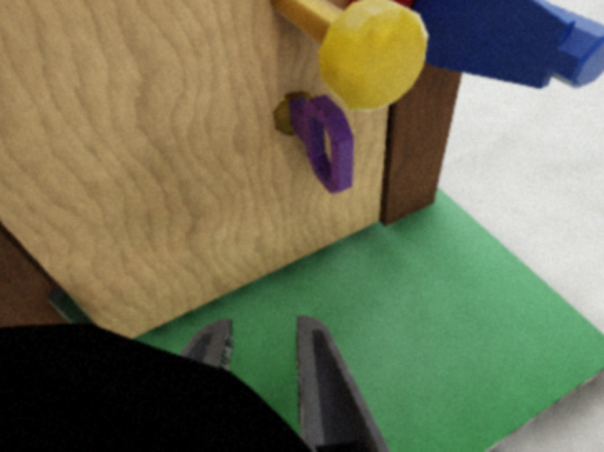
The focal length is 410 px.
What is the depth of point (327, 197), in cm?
20.0
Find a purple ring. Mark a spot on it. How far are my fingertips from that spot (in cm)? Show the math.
Where the fingertips would meet: at (263, 334), depth: about 11.3 cm
Purple ring: at (336, 177), depth: about 14.0 cm
Forward = object depth - fingertip depth = 14.0 - 11.3 = 2.7 cm
Right of the fingertips: about 2.3 cm
Down from the fingertips: about -4.3 cm
Total distance = sqrt(forward^2 + right^2 + down^2) = sqrt(2.7^2 + 2.3^2 + (-4.3)^2) = 5.6 cm
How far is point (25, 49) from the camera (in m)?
0.11
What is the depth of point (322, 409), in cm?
8.0
